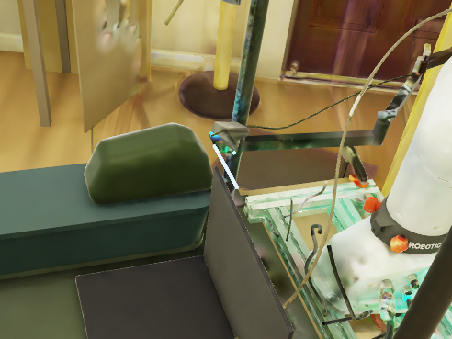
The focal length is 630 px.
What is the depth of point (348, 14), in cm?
275.1
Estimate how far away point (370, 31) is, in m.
2.816
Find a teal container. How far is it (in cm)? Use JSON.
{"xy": [35, 229], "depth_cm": 96.1}
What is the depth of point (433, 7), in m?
2.715
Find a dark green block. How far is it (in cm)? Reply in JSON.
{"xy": [153, 157], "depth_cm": 97.0}
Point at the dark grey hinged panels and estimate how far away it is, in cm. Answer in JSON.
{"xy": [185, 308], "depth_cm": 102.6}
